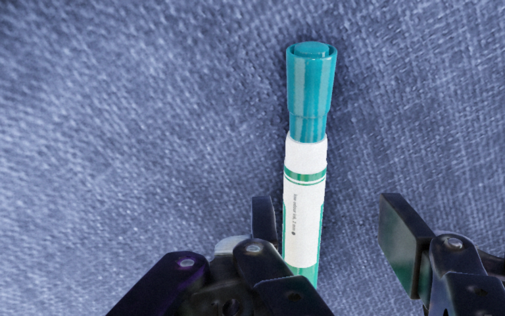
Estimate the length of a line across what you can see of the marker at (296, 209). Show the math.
Actual size ≈ 1.7 cm
Opposite edges: (282, 209), (322, 211)
Size in the image = √((322 - 282)² + (211 - 209)²) = 40 px
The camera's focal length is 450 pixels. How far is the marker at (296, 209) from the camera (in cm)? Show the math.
Distance = focal length × actual size / size in the image = 450 × 1.7 / 40 = 19.1 cm
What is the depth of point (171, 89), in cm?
17.4
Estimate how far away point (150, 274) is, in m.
0.113
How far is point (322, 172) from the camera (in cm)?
17.9
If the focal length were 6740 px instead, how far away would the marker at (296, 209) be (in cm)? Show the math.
Distance = focal length × actual size / size in the image = 6740 × 1.7 / 40 = 286.4 cm
